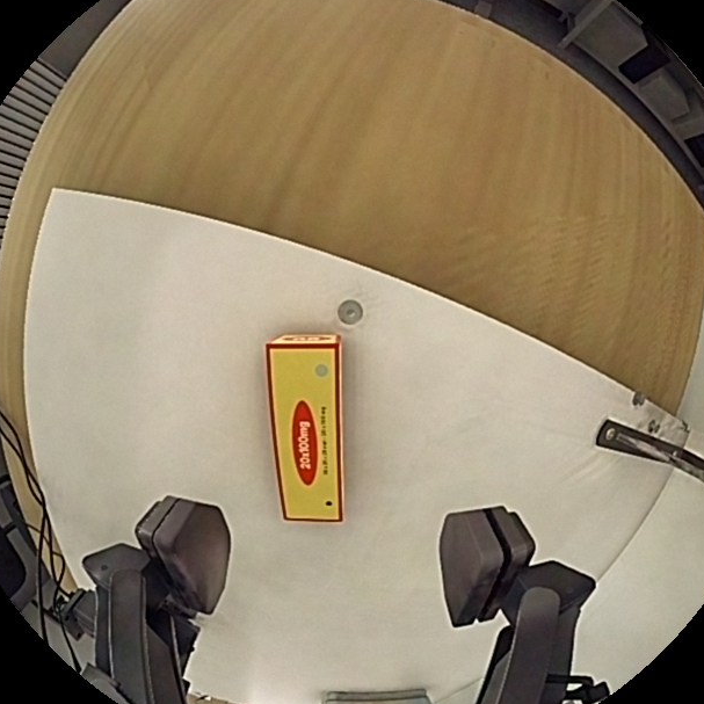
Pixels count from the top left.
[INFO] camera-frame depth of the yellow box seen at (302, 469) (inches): 4.5
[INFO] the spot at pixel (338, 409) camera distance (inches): 4.3
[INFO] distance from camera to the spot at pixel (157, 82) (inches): 4.5
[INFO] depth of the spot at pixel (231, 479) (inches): 5.6
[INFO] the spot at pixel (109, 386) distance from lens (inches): 5.2
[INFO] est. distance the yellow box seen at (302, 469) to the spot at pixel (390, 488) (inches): 2.2
